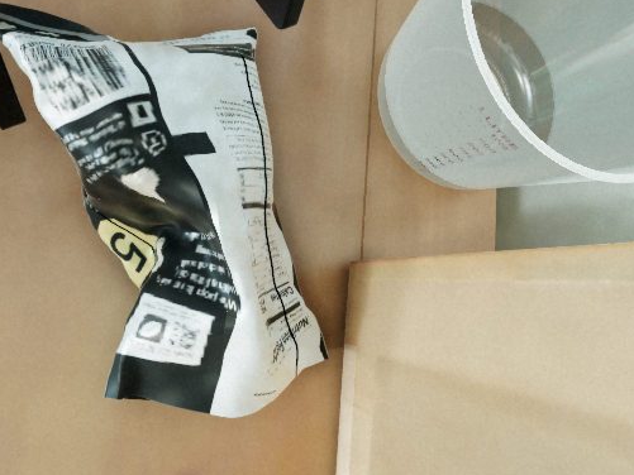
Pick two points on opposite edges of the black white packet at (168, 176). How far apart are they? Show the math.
Actual size ≈ 15.0 cm
Opposite edges: (127, 41), (242, 416)
Size in pixels = √((242 - 127)² + (416 - 41)²) = 392 px
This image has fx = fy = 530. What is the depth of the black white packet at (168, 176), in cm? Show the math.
Depth = focal length × actual size / size in pixels = 530 × 15.0 / 392 = 20.3 cm
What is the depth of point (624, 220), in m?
0.27
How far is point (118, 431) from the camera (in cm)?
25.0
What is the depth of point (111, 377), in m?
0.20
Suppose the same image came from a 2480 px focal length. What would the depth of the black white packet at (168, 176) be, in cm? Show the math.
Depth = focal length × actual size / size in pixels = 2480 × 15.0 / 392 = 94.9 cm
